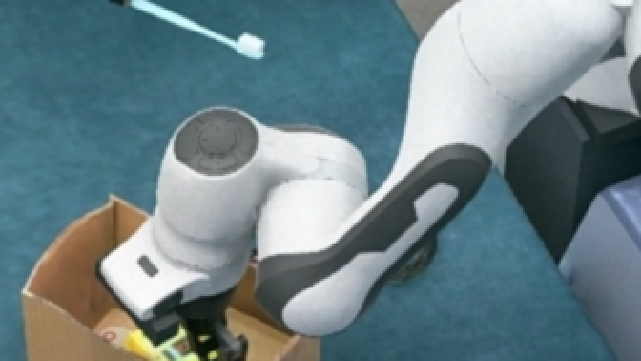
If I'm looking through this camera, how far away is the surface at (62, 119)? Reply in plain English.
That's 400 centimetres.
what's the real distance the toothbrush at pixel (245, 48) to the surface at (453, 63)
Reply in plain English.
My estimate is 52 centimetres.
Please report the distance between the lens and the toothbrush at pixel (245, 48). Reply in plain English.
Approximately 381 centimetres.
How far is the surface at (453, 63) from me, looking through this camera? Reply in plain English.
About 332 centimetres.
